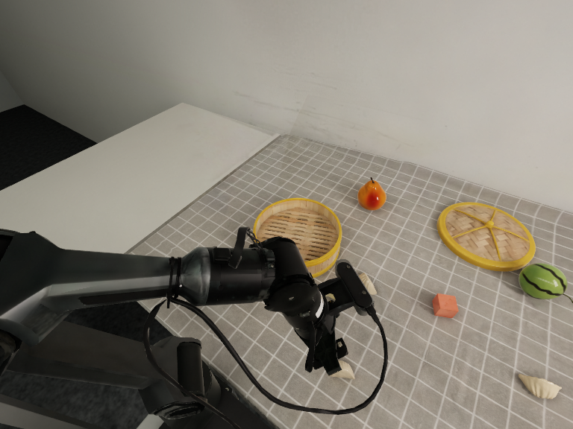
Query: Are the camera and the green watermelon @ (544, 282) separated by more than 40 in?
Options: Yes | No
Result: No
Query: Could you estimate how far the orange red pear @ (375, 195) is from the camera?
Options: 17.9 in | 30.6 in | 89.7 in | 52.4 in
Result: 30.6 in
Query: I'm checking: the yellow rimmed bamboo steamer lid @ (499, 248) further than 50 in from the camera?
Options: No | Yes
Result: No
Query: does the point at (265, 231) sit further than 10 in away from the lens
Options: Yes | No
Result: Yes
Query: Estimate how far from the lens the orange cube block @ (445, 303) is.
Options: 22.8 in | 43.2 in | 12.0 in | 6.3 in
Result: 22.8 in
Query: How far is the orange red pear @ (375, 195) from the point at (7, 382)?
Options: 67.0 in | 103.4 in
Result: 67.0 in
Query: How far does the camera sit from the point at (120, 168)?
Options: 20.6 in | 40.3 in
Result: 40.3 in
